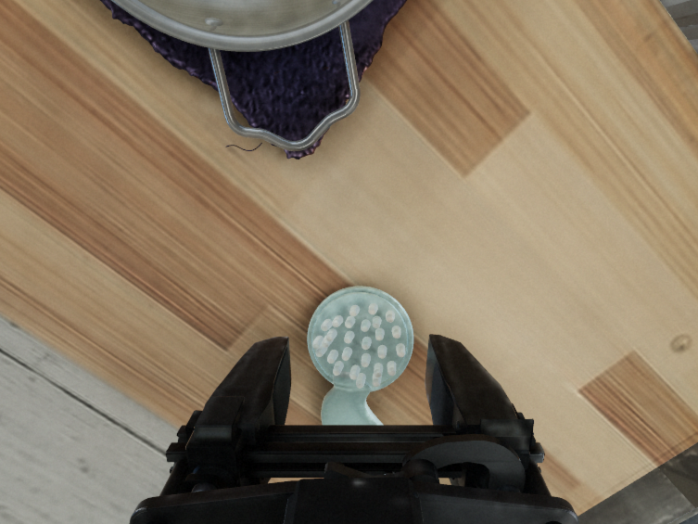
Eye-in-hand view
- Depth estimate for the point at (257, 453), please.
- 11 cm
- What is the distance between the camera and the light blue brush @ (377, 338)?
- 15 cm
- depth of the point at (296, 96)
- 14 cm
